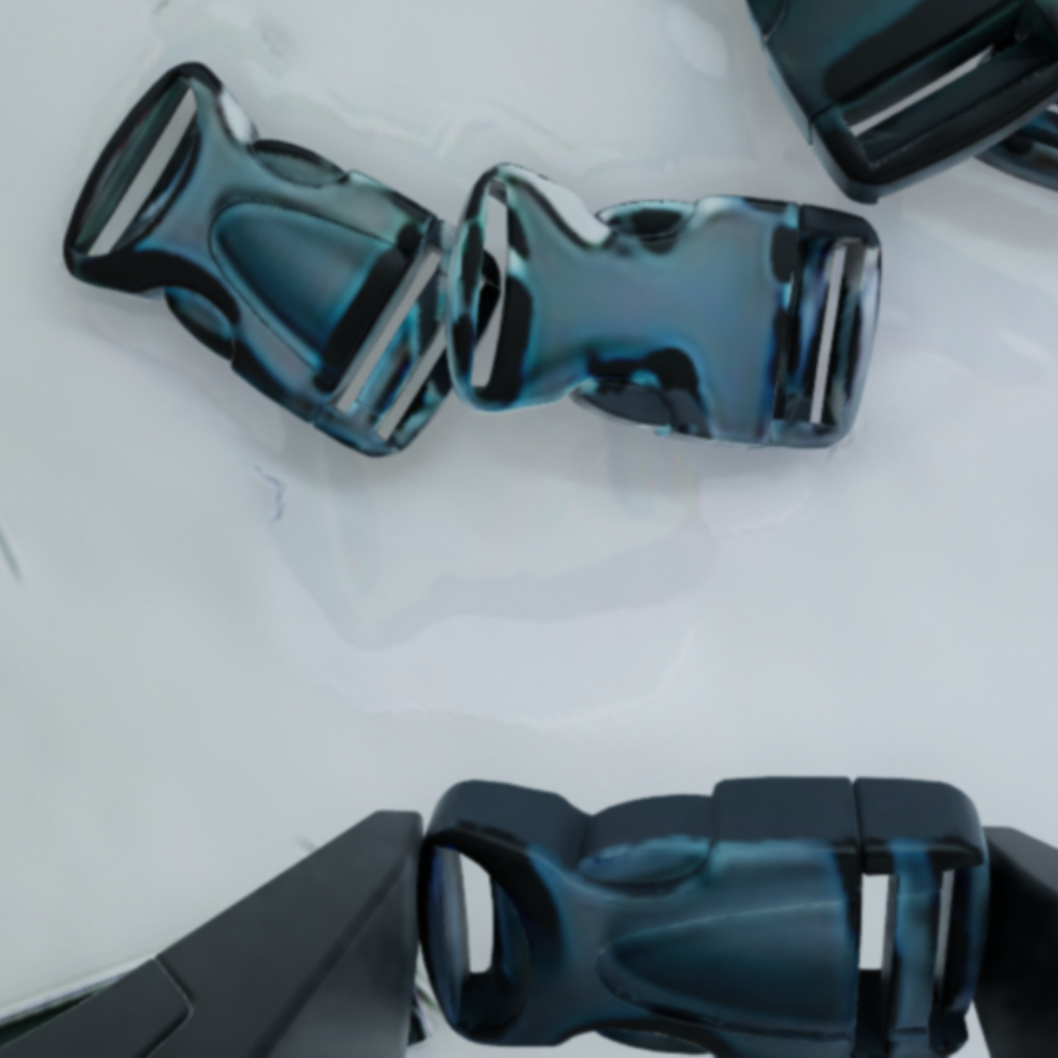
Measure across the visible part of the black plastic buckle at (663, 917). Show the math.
Actual span ~ 4.6 cm
Opposite edges: (416, 917), (987, 917)
Apparent span = 987 - 416 = 571 px
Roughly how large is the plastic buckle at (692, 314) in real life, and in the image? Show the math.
Actual span ~ 4.8 cm
Opposite edges: (446, 281), (874, 340)
Apparent span = sqrt((874 - 446)**2 + (340 - 281)**2) = 432 px
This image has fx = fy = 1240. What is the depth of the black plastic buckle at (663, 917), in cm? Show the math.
Depth = focal length * actual span / apparent span = 1240 * 4.6 / 571 = 10.0 cm
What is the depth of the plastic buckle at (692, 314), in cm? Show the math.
Depth = focal length * actual span / apparent span = 1240 * 4.8 / 432 = 13.8 cm
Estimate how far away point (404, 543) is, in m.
0.151
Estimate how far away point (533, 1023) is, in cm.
10.3
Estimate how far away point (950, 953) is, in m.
0.101
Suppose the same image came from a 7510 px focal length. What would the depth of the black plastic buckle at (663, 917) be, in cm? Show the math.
Depth = focal length * actual span / apparent span = 7510 * 4.6 / 571 = 60.5 cm
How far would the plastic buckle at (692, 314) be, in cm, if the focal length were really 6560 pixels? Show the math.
Depth = focal length * actual span / apparent span = 6560 * 4.8 / 432 = 72.9 cm
